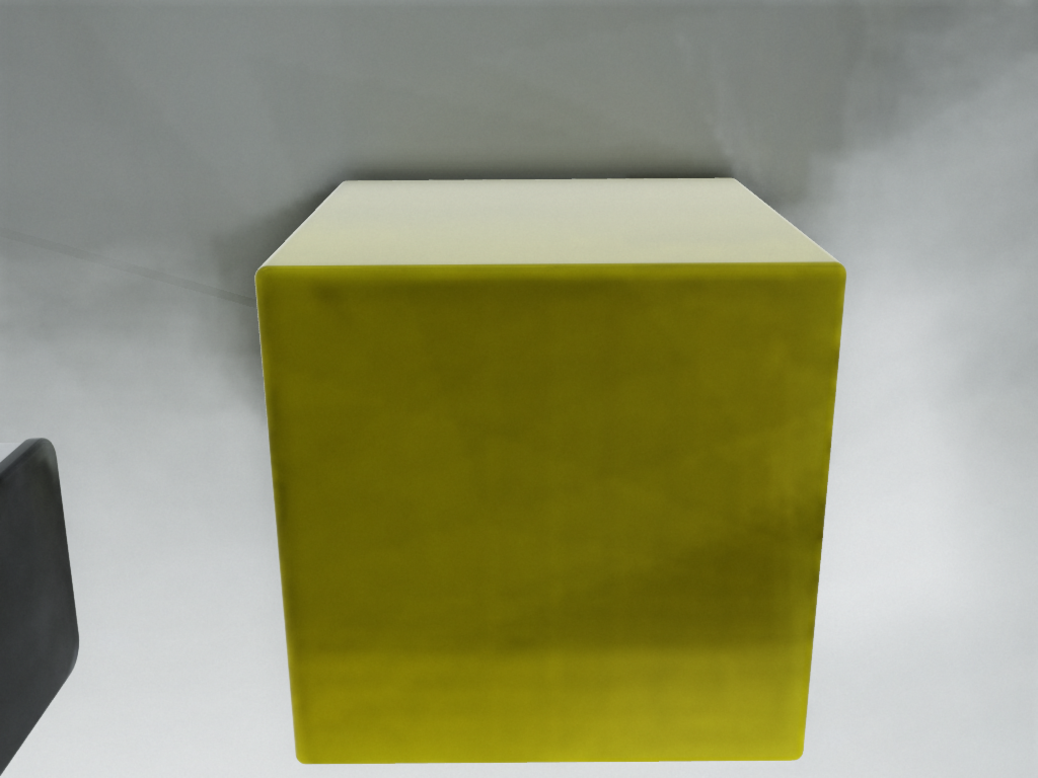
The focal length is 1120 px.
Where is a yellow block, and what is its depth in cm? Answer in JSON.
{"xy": [493, 486], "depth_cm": 9.8}
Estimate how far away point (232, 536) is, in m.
0.154
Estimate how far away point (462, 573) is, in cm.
10.1
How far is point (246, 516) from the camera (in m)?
0.153
